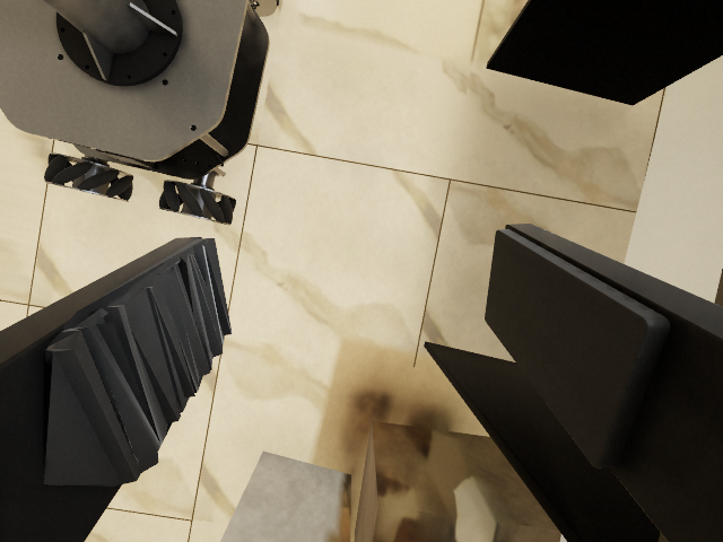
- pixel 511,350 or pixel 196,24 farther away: pixel 196,24
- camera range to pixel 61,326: 42 mm
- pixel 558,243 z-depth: 67 mm
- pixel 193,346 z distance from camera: 70 mm
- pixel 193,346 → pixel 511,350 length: 73 mm
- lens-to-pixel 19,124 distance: 667 mm
